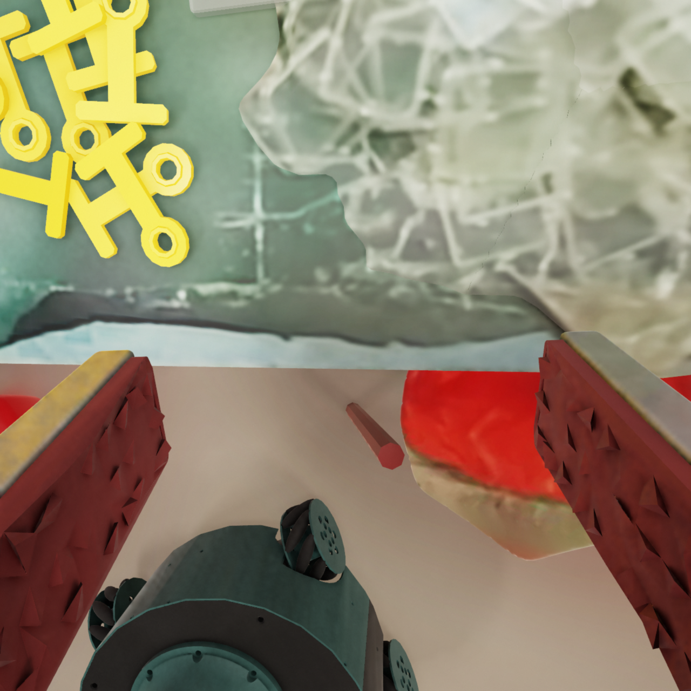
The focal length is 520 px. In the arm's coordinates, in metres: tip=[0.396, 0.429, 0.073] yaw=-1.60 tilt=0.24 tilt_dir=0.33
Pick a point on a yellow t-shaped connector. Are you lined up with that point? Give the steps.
Yellow t-shaped connector: pixel (119, 44)
Spot straight below the gripper: (379, 302)
Error right in the image ≈ -0.095 m
Error up in the image ≈ 0.102 m
Image right, in the arm's axes = (cos(yaw), sin(yaw)) = (cos(-1.60), sin(-1.60)) = (-0.029, -1.000)
Image up, in the arm's axes = (-sin(yaw), cos(yaw)) = (1.000, -0.029)
Move = error right * image right + error up * image up = -0.095 * (-0.029, -1.000) + 0.102 * (1.000, -0.029) = (0.105, 0.092) m
New position = tip + move = (0.396, 0.429) + (0.105, 0.092) = (0.501, 0.521) m
Length of the move = sqrt(0.105^2 + 0.092^2) = 0.140 m
Lined up (within 0.02 m)? 0.140 >= 0.02, so no
